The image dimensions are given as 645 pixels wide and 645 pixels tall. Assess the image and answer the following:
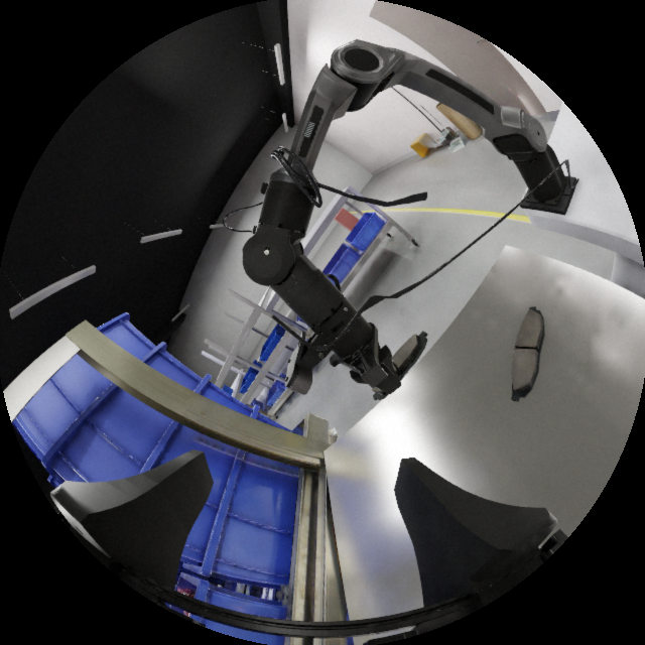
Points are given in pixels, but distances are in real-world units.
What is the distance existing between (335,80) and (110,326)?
2.363 ft

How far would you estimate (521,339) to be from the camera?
0.192 meters

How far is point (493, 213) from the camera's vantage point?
1250 mm

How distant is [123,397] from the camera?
340 millimetres

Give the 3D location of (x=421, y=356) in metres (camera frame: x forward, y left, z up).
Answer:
(1.376, -0.654, -0.222)

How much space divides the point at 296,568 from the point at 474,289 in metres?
1.549

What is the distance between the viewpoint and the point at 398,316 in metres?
1.821

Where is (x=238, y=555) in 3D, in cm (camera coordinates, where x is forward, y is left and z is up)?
(22.6, 15.1, -41.9)

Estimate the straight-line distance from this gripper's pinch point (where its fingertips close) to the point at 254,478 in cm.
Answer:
45.3

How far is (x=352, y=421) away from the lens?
163.5cm

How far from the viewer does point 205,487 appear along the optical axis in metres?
0.072

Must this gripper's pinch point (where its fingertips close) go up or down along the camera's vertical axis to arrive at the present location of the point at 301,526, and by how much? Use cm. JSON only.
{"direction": "down", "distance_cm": 29.8}

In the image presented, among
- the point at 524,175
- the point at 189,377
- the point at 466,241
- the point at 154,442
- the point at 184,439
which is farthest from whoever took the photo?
the point at 466,241

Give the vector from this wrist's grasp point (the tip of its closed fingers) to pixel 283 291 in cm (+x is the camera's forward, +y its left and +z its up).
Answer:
(16.2, 3.2, 10.1)

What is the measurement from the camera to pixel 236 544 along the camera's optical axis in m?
0.245

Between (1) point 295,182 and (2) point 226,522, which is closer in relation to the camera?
(1) point 295,182

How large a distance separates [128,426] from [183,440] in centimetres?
12.8

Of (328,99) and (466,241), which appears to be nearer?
(328,99)

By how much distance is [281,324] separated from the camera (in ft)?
0.710

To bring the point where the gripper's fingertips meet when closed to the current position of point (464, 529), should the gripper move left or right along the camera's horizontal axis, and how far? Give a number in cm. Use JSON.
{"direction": "right", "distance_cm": 4.5}

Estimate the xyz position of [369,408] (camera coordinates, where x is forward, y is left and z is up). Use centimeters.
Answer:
(155.4, -34.5, -63.5)

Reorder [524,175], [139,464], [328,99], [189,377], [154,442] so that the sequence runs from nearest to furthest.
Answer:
[328,99] < [524,175] < [139,464] < [154,442] < [189,377]

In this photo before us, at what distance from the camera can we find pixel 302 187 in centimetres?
19.3

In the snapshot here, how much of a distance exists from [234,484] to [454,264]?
1805 millimetres

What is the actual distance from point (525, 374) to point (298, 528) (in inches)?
16.54

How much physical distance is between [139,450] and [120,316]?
40.3 centimetres

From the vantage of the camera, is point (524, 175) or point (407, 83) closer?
point (407, 83)
